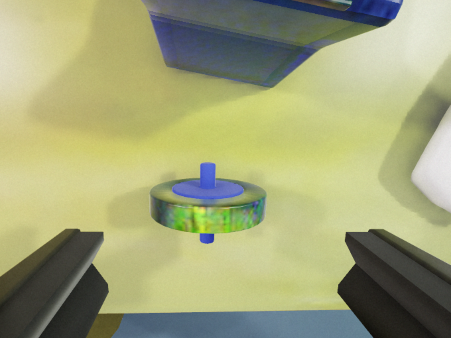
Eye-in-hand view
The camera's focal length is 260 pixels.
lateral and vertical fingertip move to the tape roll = left by 1 centimeter / up by 1 centimeter
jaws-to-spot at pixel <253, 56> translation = right by 2 centimeters / up by 7 centimeters / forward by 3 centimeters
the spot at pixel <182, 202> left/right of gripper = left
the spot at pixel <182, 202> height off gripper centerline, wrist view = up by 1 centimeter
